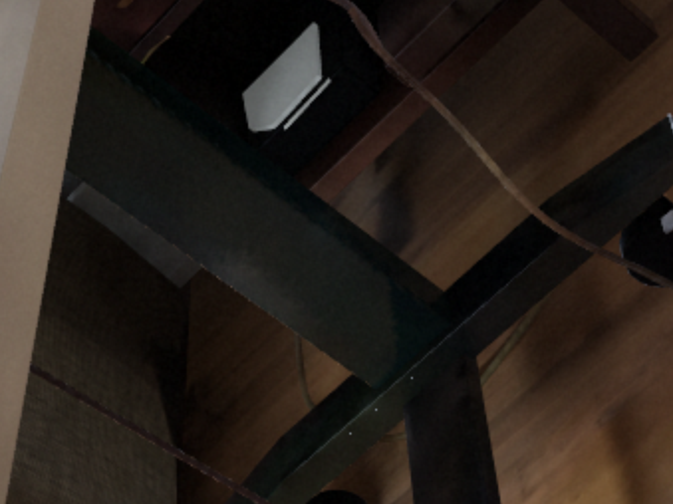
<question>What is the distance between the camera and the point at [537, 483]?</question>
<answer>approx. 1.73 m</answer>
<question>Of the point at [118, 475] and the point at [441, 415], which has the smaller depth?</question>
<answer>the point at [441, 415]</answer>
<question>Where along the depth axis is the point at [394, 181], counting from the camera?</question>
<answer>approx. 2.34 m</answer>
